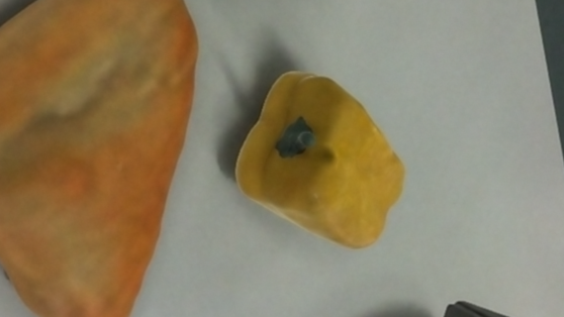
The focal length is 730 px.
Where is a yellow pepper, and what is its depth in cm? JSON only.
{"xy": [327, 154], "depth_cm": 28.9}
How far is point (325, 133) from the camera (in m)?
0.291
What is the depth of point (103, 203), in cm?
24.5
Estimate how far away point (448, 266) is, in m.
0.495
